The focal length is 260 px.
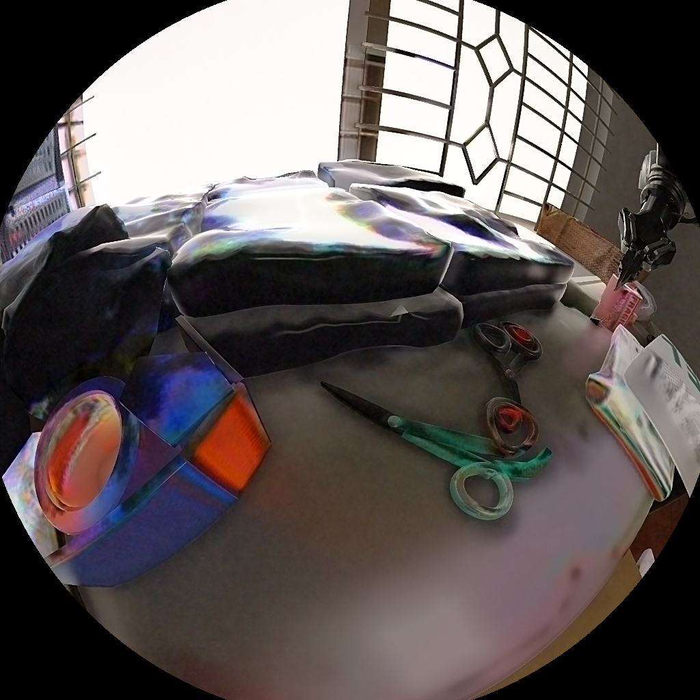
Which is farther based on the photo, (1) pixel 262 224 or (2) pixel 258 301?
(1) pixel 262 224

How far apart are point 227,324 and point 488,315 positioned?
221 millimetres

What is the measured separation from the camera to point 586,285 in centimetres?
29.9

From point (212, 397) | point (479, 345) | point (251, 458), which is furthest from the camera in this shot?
point (479, 345)

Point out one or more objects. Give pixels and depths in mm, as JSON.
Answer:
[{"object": "green scissors", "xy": [446, 445], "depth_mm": 138}, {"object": "black scissors", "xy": [504, 333], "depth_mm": 210}, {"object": "bagged black shirt", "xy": [275, 240], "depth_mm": 154}]

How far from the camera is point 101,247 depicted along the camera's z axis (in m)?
0.124

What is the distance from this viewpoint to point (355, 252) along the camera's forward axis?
163 millimetres

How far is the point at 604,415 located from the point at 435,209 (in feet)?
0.963

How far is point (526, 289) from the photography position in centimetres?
23.0

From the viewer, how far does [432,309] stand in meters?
0.176

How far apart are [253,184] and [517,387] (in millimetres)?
492

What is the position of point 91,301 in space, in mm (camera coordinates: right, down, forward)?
(-187, -35, 115)

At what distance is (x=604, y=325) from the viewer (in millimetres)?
271

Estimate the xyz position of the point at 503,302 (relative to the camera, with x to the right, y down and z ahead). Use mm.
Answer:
(149, -46, 215)

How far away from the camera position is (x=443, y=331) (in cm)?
18.2

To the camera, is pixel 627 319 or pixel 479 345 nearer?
pixel 479 345

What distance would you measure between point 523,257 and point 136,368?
30.9cm

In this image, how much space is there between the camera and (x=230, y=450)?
0.094m
